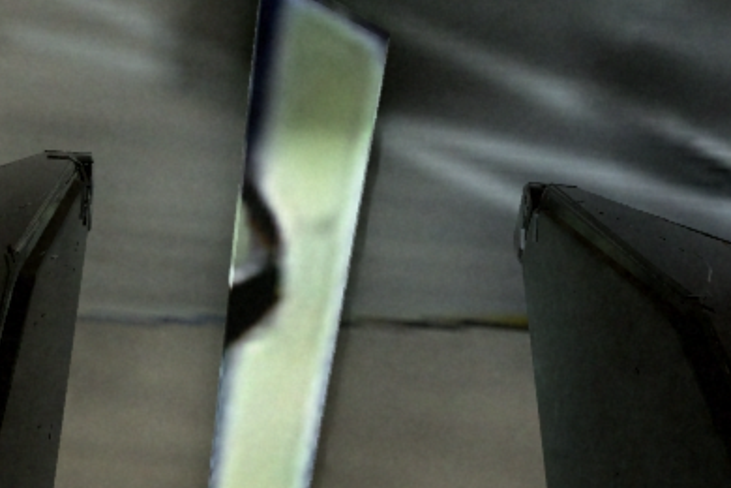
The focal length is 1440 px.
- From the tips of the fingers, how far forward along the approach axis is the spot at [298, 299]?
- 13 mm
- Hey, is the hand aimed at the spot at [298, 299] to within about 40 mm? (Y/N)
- Y
